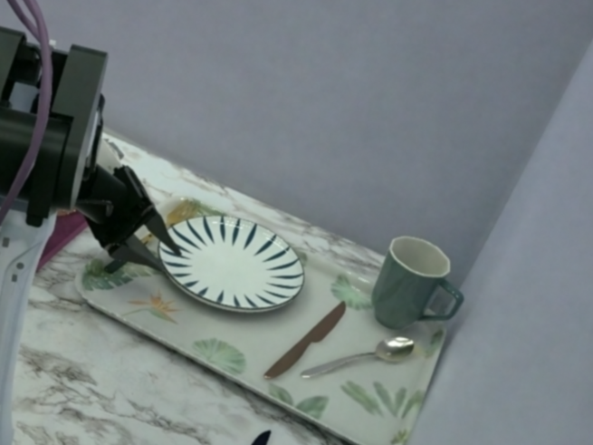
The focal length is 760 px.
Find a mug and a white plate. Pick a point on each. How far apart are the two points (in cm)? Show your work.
Mug: at (407, 257), depth ≈ 105.2 cm
White plate: at (208, 248), depth ≈ 108.3 cm
Gap across the image ≈ 27.8 cm
Depth gap = 108.3 − 105.2 = 3.1 cm
Straight-line distance = √(gap across the image² + depth gap²) = √(27.8² + 3.1²) = 28.0 cm
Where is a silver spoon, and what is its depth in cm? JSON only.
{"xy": [399, 350], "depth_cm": 101.1}
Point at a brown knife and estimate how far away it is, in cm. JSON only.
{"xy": [284, 360], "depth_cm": 93.9}
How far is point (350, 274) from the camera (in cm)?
110.7
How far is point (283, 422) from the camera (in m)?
0.870
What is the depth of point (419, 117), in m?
1.090
